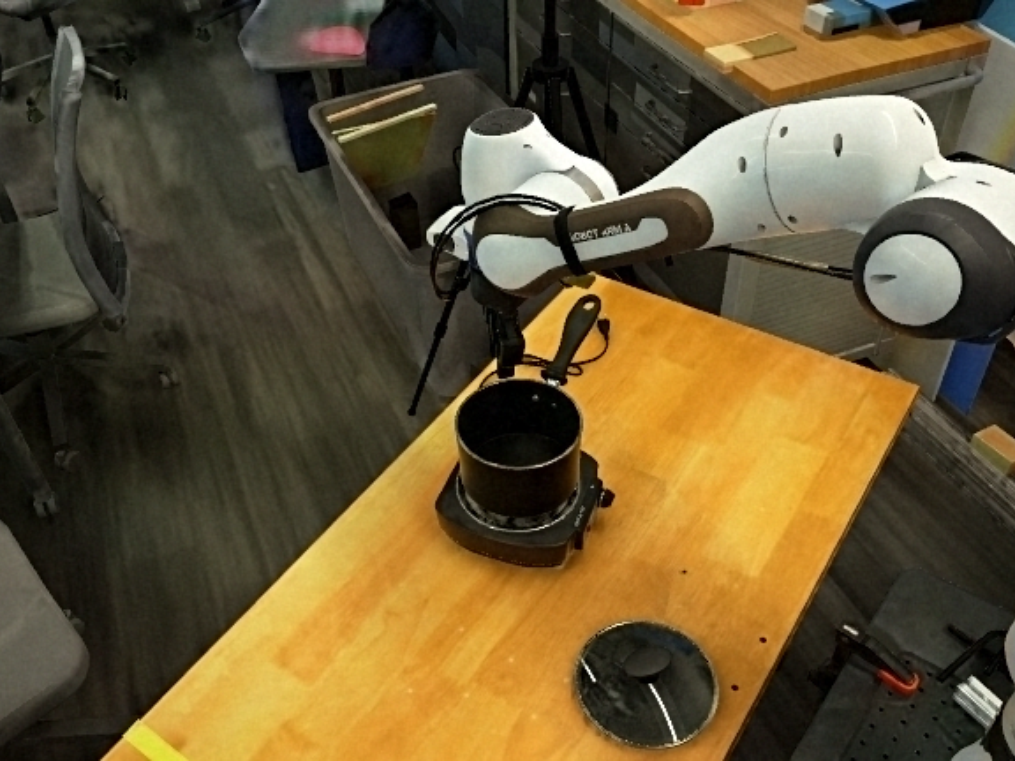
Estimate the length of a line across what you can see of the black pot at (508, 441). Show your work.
True size ≈ 14.7 cm
Opposite edges: (468, 395), (579, 409)
Size in the image = √((579 − 468)² + (409 − 395)²) = 112 px
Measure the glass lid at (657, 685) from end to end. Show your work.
True size ≈ 16.7 cm
Opposite edges: (574, 685), (717, 685)
Size in the image = 717 − 574 = 143 px
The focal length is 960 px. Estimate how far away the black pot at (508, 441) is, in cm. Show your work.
Distance = focal length × true size / size in the image = 960 × 14.7 / 112 = 126.0 cm
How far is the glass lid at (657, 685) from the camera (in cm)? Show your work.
Distance = focal length × true size / size in the image = 960 × 16.7 / 143 = 112.1 cm
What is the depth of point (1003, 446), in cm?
220.2
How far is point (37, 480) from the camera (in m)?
2.286
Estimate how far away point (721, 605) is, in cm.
122.6
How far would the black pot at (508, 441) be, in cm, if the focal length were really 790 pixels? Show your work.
Distance = focal length × true size / size in the image = 790 × 14.7 / 112 = 103.7 cm
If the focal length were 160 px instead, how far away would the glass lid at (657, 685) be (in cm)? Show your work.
Distance = focal length × true size / size in the image = 160 × 16.7 / 143 = 18.7 cm
